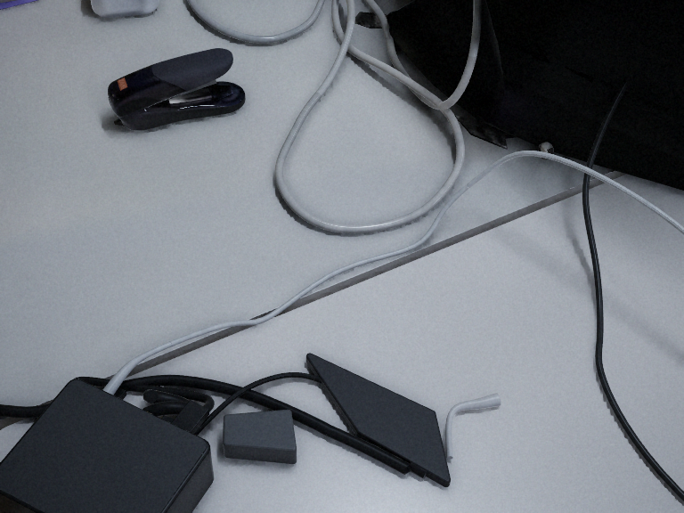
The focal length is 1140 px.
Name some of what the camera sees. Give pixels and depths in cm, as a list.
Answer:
- flat black slab [391,418]: 90.3 cm
- black stapler [172,97]: 111.3 cm

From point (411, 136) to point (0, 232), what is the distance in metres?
0.402

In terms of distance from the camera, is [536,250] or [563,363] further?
[536,250]

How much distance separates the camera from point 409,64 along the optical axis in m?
1.194

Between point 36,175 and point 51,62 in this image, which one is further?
point 51,62

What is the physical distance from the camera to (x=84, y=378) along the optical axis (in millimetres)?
924

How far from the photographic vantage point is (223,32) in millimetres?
1207

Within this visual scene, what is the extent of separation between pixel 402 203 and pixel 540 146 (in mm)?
151

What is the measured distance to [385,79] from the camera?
3.865ft

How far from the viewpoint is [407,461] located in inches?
34.68

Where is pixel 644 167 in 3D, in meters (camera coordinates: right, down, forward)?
(0.288, -0.084, 1.081)

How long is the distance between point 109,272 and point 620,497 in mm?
471

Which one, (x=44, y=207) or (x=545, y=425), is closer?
(x=545, y=425)

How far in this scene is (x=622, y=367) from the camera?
95.3 cm

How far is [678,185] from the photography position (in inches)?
42.47

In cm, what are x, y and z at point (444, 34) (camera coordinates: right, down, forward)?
(10.6, -22.8, 116.7)

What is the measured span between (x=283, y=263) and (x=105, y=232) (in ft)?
0.546

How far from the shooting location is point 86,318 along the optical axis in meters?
0.971
